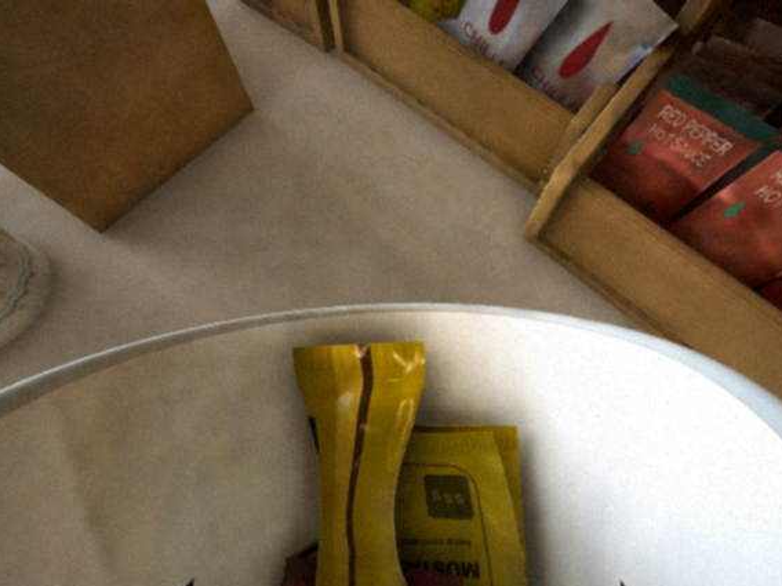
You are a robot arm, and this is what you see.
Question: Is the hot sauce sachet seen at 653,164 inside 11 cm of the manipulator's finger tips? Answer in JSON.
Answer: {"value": false}

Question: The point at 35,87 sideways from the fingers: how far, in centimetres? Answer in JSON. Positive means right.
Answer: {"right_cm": -13.8}

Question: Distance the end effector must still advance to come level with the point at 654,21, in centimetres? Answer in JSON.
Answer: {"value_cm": 7.3}

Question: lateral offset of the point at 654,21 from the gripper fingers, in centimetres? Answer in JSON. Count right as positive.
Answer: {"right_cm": 8.5}

